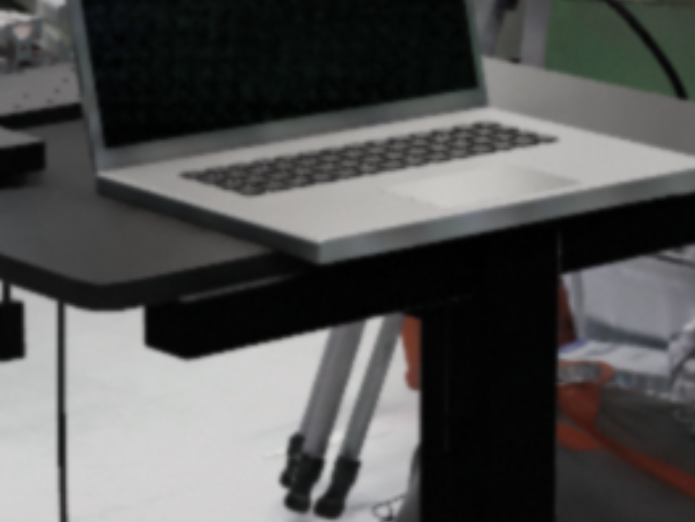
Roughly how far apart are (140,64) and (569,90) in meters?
0.401

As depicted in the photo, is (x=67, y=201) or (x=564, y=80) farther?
(x=564, y=80)

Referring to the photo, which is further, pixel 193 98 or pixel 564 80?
pixel 564 80

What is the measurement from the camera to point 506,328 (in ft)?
6.209

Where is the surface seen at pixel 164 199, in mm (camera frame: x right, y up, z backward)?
(-104, 35, -1862)

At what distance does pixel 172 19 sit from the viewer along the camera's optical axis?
1950mm

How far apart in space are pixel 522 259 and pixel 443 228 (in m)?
0.092

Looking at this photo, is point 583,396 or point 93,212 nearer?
point 93,212

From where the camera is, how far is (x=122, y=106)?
192.4 cm

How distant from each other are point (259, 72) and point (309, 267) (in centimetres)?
21.4

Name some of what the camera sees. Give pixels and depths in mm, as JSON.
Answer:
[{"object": "laptop", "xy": [190, 6], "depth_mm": 1959}]

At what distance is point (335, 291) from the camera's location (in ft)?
5.951

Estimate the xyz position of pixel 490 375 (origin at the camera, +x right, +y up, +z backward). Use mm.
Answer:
(83, -66, -1892)

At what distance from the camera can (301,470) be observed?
354.4cm

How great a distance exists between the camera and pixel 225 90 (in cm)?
197.1

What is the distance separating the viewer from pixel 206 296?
1.757m

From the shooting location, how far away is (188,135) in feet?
6.407

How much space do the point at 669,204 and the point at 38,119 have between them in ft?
1.369
